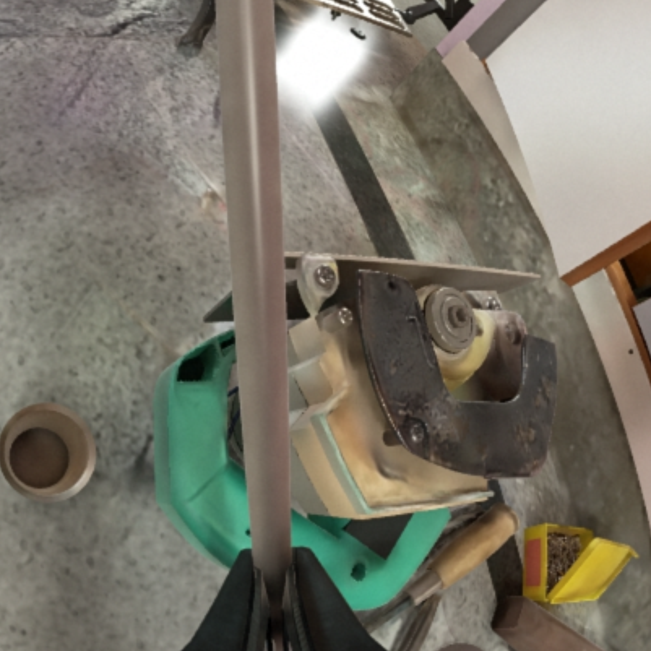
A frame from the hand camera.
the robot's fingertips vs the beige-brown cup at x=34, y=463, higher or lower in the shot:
Lower
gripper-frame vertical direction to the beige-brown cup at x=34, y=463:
Down
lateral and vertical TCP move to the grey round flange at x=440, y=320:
Right 3.2 inches, up 0.5 inches
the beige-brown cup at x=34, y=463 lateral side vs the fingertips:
Left
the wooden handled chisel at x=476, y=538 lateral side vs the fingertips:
Right
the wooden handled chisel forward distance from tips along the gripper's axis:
8.2 inches
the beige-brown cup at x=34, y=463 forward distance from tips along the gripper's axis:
7.1 inches
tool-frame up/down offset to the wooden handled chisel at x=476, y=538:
Down 7.7 inches
